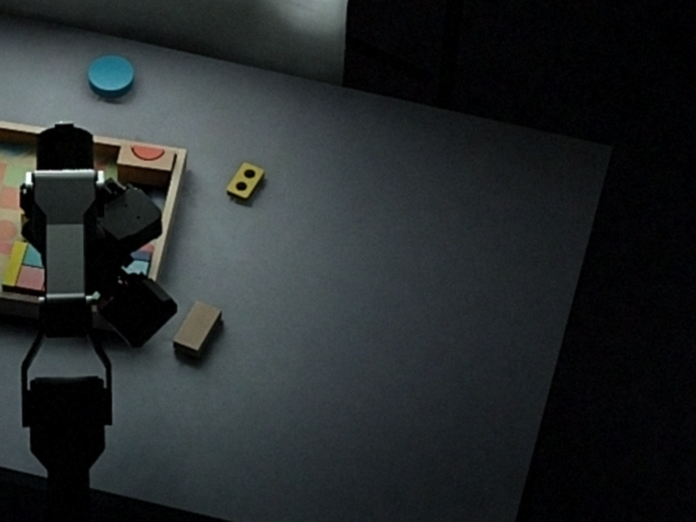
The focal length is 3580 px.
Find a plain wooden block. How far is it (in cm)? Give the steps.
Position in the image: (192, 328)
Opposite edges: (183, 352), (211, 305)
Size in the image = √((211 - 183)² + (352 - 305)²) = 55 px
Physical size ≈ 6.1 cm
Depth = focal length × physical size / size in the image = 3580 × 6.1 / 55 = 397.1 cm
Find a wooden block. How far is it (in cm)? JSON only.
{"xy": [158, 168], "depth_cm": 389.3}
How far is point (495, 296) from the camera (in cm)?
384.7
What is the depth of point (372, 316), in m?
3.823
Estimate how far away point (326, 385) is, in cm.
376.3
